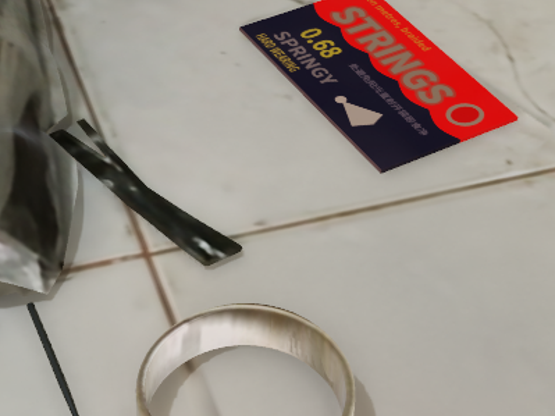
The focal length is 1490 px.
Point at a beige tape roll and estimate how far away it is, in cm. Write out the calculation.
Pixel: (170, 344)
Edge pixels: (136, 410), (353, 410)
Apparent span = 353 − 136 = 217 px
True span ≈ 8.0 cm
Depth = focal length × true span ÷ apparent span = 1490 × 8.0 ÷ 217 = 54.9 cm
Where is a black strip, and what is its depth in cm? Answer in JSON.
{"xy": [216, 245], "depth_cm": 64.8}
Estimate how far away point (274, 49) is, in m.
0.763
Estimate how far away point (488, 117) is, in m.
0.723
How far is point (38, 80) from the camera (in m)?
0.714
